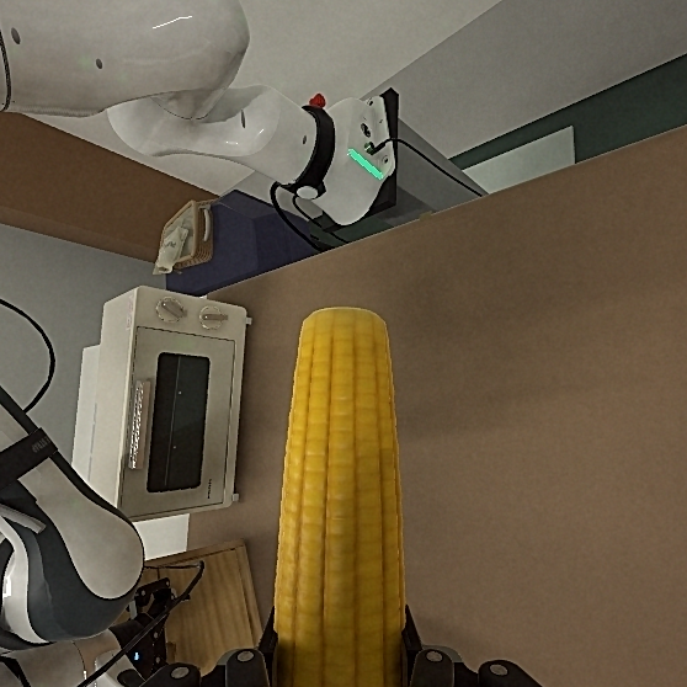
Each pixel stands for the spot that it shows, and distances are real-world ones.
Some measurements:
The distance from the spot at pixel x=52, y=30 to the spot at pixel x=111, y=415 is 0.488 metres.
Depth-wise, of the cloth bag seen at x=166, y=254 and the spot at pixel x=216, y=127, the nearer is the spot at pixel x=216, y=127.
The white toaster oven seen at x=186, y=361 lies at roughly 0.656 metres from the camera.
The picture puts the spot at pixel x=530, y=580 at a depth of 0.341 metres.
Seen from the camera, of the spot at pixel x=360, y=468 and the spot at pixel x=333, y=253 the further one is the spot at pixel x=333, y=253.
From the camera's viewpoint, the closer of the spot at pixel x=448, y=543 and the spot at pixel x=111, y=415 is the spot at pixel x=448, y=543.
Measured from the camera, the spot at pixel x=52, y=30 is 0.383 metres away.
